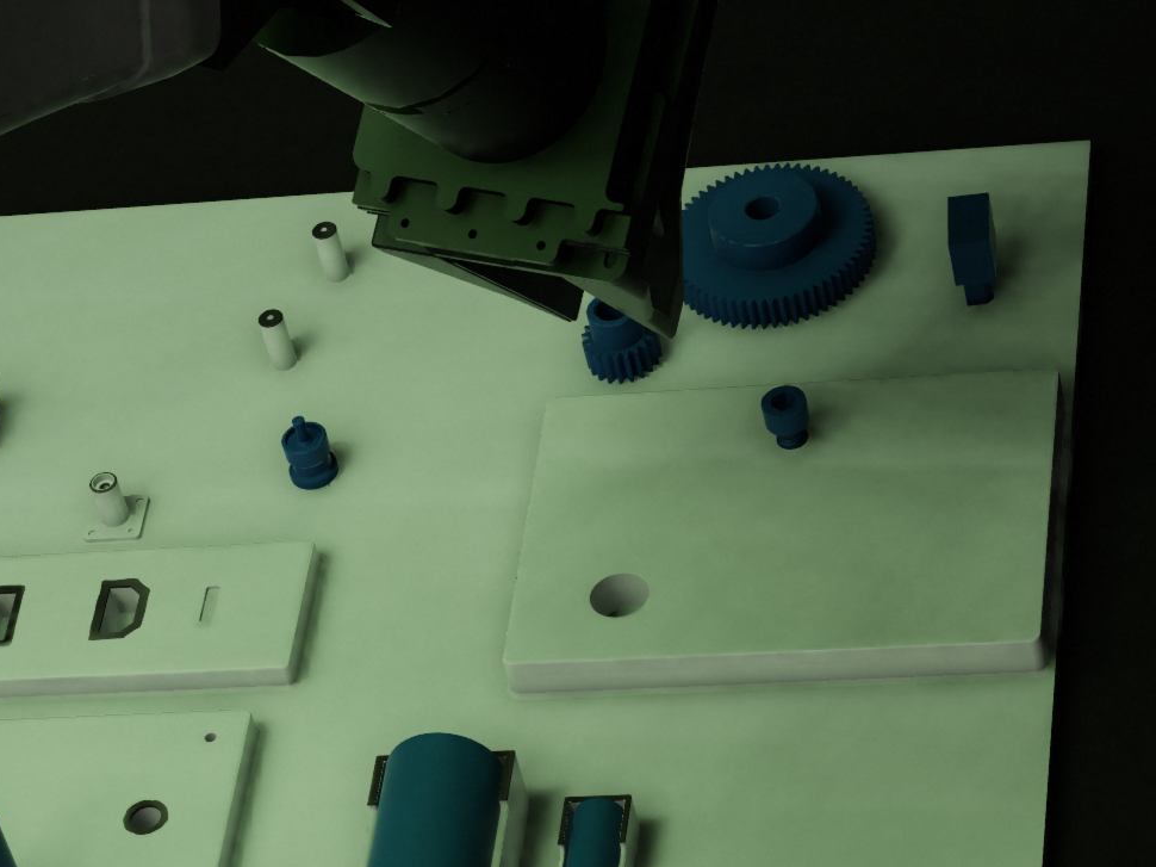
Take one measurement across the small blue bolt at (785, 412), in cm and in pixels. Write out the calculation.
Actual size ≈ 1.9 cm
Edges: (780, 386), (794, 449)
Apparent size = sqrt((794 - 780)^2 + (449 - 386)^2) = 65 px
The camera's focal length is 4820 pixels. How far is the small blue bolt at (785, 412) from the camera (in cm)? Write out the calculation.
Depth = focal length * actual size / apparent size = 4820 * 1.9 / 65 = 140.9 cm
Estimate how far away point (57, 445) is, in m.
1.462
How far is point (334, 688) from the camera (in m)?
1.365
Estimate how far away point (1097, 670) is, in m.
1.315
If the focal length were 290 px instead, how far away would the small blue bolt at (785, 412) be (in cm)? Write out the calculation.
Depth = focal length * actual size / apparent size = 290 * 1.9 / 65 = 8.5 cm
